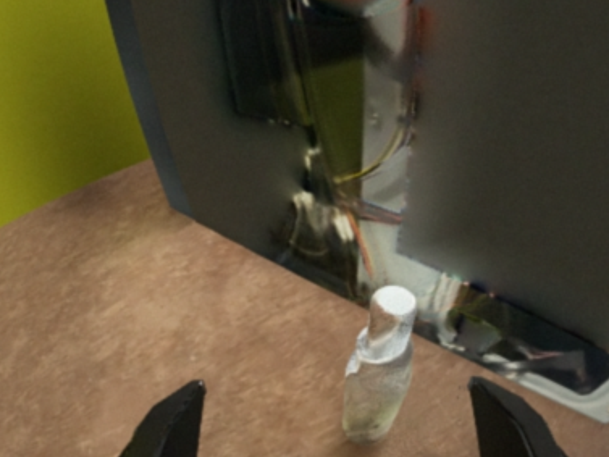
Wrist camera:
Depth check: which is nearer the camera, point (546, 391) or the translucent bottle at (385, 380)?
the translucent bottle at (385, 380)
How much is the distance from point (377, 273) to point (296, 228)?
approximately 2.5 in
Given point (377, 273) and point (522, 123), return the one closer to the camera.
point (522, 123)
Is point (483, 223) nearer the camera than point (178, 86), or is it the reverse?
point (483, 223)
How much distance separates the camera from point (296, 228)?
approximately 9.7 in
